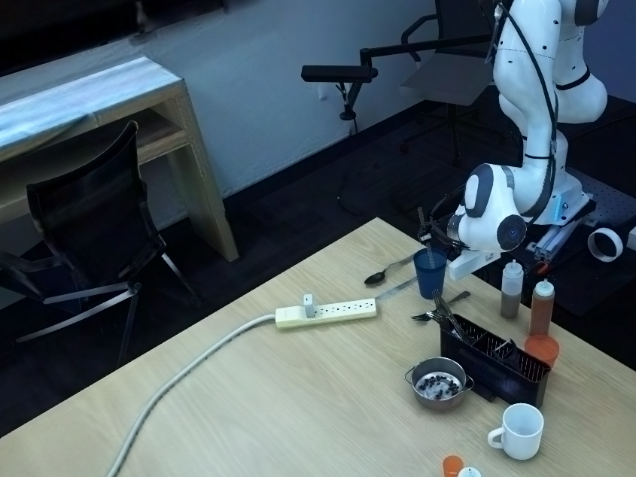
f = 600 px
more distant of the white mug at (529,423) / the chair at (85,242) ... The chair.
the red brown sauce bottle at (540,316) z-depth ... 1.4 meters.
